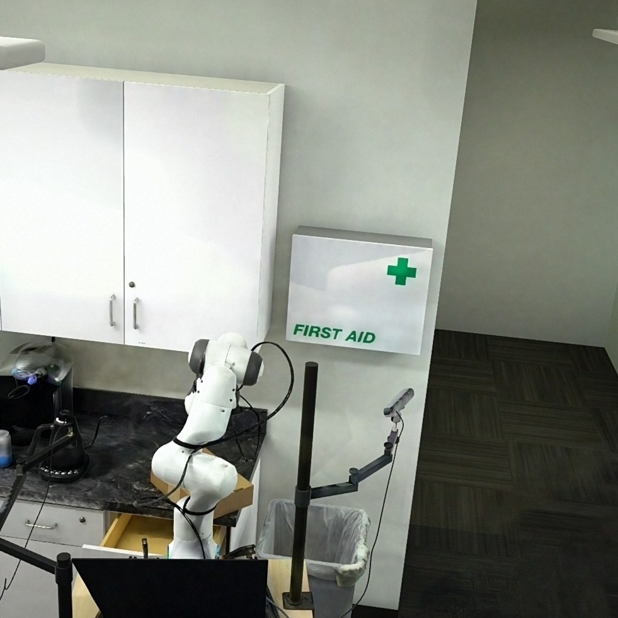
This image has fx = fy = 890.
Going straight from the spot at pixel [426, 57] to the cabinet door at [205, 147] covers 81 cm.
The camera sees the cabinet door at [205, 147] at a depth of 285 cm.
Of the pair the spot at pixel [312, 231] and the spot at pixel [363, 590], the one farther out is the spot at pixel [363, 590].
